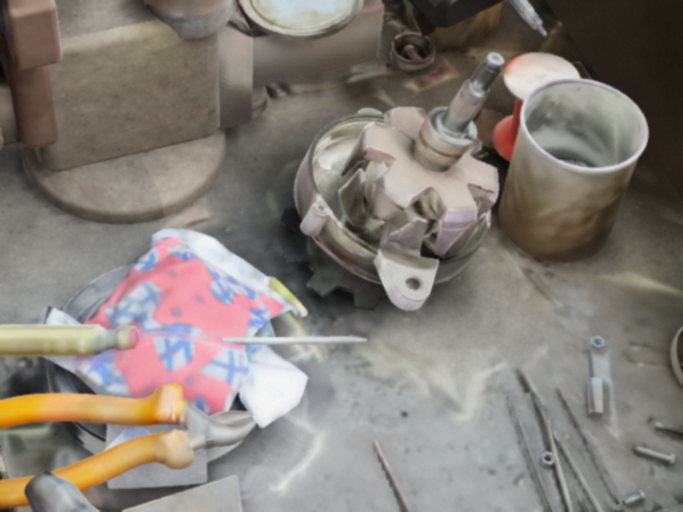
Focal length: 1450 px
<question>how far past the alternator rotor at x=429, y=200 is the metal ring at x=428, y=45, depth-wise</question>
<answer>Approx. 224 millimetres</answer>
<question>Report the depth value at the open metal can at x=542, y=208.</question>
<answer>Approx. 992 millimetres</answer>
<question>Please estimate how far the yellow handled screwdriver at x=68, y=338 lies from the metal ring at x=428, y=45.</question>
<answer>Approx. 419 millimetres</answer>
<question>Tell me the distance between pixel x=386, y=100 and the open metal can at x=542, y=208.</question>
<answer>Approx. 188 millimetres</answer>
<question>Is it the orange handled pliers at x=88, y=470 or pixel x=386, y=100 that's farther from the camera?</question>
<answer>Pixel x=386, y=100</answer>
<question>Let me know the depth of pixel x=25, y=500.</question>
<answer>Approx. 829 millimetres</answer>
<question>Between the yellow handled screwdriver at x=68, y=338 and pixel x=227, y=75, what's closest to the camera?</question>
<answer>The yellow handled screwdriver at x=68, y=338</answer>
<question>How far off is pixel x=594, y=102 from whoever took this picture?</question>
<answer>Approx. 1014 millimetres</answer>
